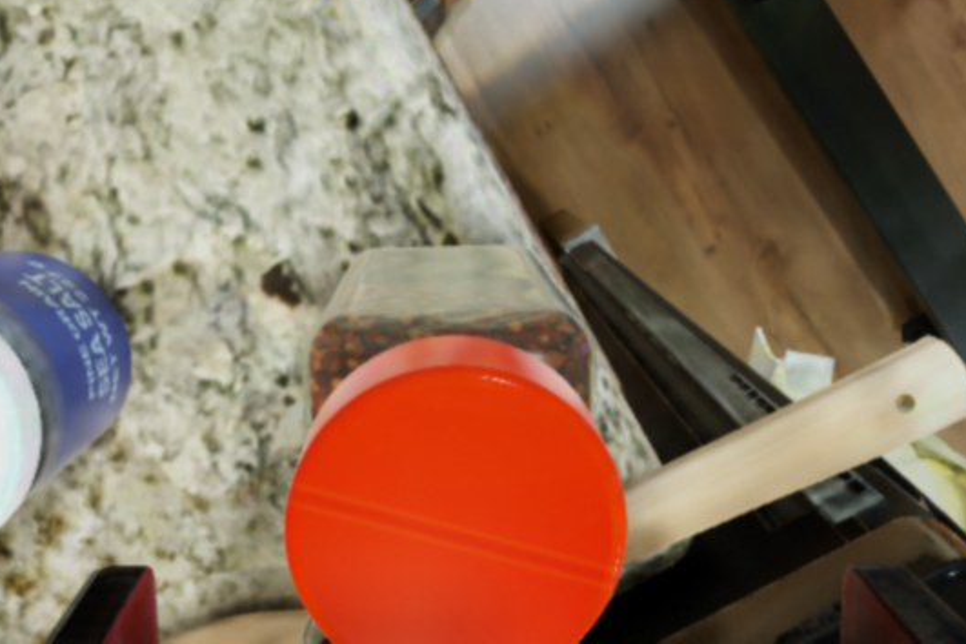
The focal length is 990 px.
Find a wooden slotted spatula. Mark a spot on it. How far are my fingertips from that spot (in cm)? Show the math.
Where the fingertips would meet: at (488, 592), depth ≈ 13.9 cm
Wooden slotted spatula: at (786, 453), depth ≈ 30.3 cm
Ahead = object depth − fingertip depth = 30.3 − 13.9 = 16.4 cm
Right of the fingertips ≈ 10.2 cm
Down from the fingertips ≈ 0.9 cm
Straight-line distance = √(ahead² + right² + down²) = √(16.4² + 10.2² + 0.9²) = 19.3 cm
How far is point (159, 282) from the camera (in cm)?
30.2
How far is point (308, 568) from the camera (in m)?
0.160
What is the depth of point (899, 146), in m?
1.063
